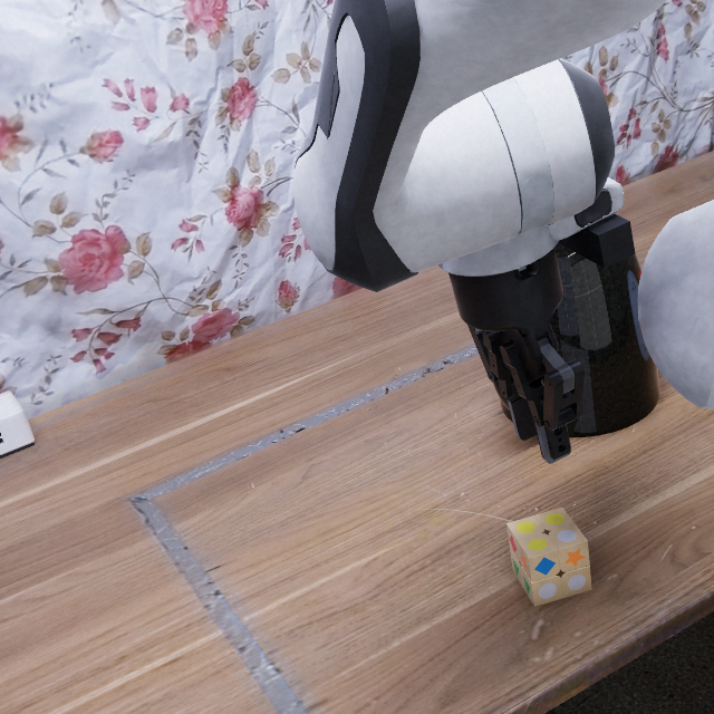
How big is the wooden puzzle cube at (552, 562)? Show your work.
Physical size ≈ 6.8 cm
Edge pixels: (538, 514), (562, 597)
Size in pixels = √((562 − 538)² + (597 − 514)²) = 86 px
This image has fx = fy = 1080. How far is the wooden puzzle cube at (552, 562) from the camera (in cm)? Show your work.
Depth = focal length × physical size / size in pixels = 1080 × 6.8 / 86 = 85.4 cm
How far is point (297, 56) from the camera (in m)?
1.305
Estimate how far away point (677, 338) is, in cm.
48.7
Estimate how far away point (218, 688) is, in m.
0.833
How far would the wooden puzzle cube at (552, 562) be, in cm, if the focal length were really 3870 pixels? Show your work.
Depth = focal length × physical size / size in pixels = 3870 × 6.8 / 86 = 306.0 cm
